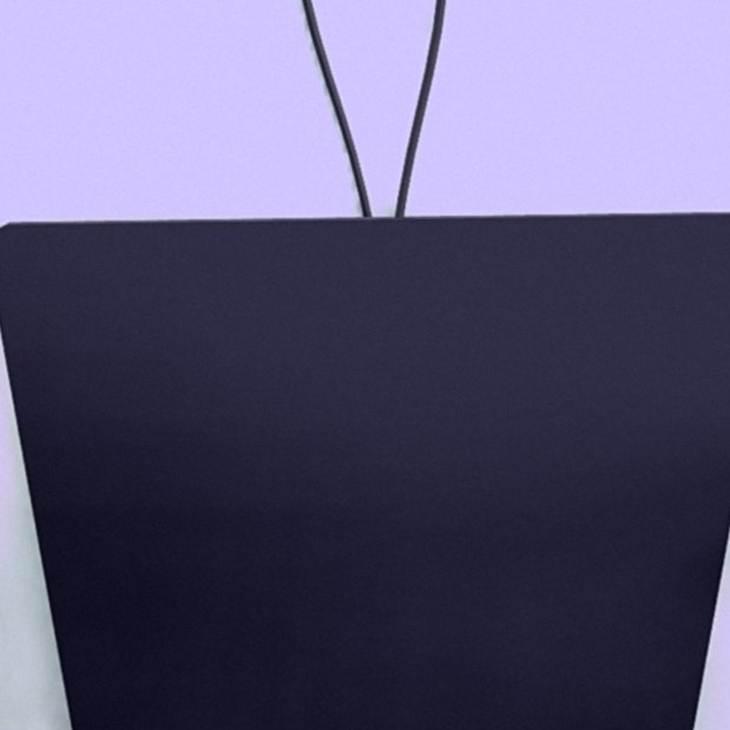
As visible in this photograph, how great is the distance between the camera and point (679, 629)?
69 millimetres

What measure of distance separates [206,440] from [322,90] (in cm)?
2.4

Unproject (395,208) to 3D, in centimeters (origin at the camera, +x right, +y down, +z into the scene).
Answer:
(0.2, -1.0, 5.8)

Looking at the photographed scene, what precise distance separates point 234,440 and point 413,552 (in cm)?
1.5

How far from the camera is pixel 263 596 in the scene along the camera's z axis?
67mm

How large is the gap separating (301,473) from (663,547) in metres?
0.026

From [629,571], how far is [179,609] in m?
0.032

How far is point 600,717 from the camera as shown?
73mm

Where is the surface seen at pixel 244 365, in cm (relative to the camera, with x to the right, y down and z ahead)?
(-0.8, 0.0, 6.0)

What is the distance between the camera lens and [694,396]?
6.2 cm

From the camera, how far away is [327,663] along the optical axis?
0.070 metres

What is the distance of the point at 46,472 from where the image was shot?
0.063 m

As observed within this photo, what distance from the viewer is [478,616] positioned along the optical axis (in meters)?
0.069

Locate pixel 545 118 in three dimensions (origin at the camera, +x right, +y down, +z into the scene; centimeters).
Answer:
(1.1, -1.4, 5.6)

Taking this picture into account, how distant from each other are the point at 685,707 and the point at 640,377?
0.029 metres

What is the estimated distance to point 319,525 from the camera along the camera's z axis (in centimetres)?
6.5

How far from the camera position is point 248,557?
0.066 metres

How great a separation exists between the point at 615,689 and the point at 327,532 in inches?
1.02
